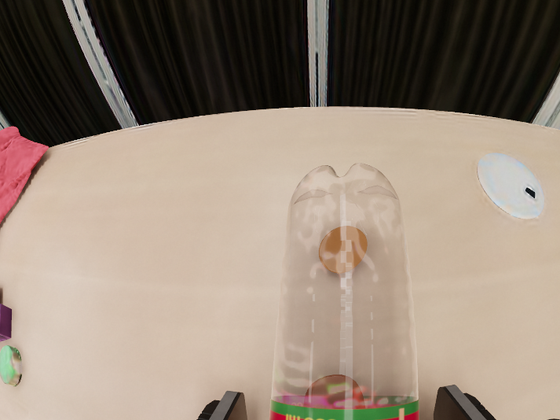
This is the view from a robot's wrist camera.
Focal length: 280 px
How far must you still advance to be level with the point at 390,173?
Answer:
4.0 inches.
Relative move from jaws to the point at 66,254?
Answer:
9.1 inches to the left; 2.1 inches up; 2.5 inches forward.
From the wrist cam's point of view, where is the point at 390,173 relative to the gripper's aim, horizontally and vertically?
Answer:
1.8 inches to the right; 4.9 inches up.
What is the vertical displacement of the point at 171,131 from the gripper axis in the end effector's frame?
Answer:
6.9 inches up.
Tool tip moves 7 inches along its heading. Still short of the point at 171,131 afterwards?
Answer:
No.
